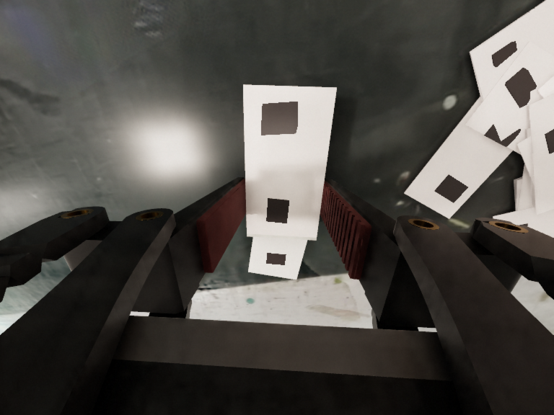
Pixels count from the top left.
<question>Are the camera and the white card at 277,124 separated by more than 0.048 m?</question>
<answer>yes</answer>
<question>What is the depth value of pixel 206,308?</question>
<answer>about 0.200 m</answer>
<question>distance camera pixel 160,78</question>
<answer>about 0.122 m</answer>
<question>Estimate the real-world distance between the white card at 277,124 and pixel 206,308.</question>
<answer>about 0.208 m</answer>
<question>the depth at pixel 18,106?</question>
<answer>about 0.131 m</answer>
